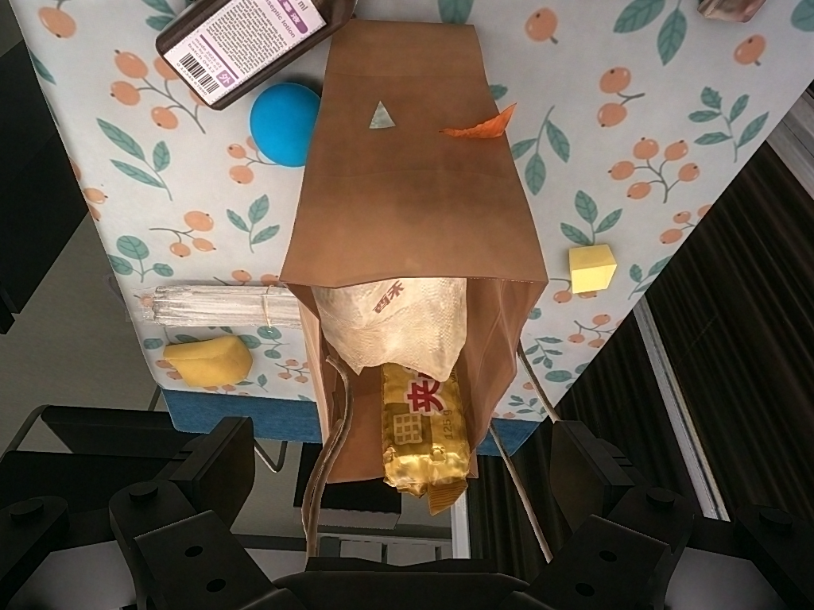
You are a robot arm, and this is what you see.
What two moves in the plane at right angles to the fingers would put the TCP in line with the brown paper bag at (424, 217)? Answer: right: 0.9 cm, then up: 6.5 cm
sideways and vertical correction to aim the gripper at the gold snack package at (438, 454)? Answer: right: 2.0 cm, then down: 7.9 cm
Describe the move, relative to the hand, that would put the fingertips at the small yellow cube block at (588, 259). Answer: right: 18.6 cm, then up: 2.0 cm, then forward: 37.3 cm
Calculate the tool-frame translation, excluding approach, that aligns the gripper with pixel (176, 120). Answer: left: 19.4 cm, then up: 14.3 cm
What's the move from fingertips to pixel (315, 337), per gripper axis? Answer: left: 4.4 cm, then up: 0.6 cm, then forward: 10.2 cm
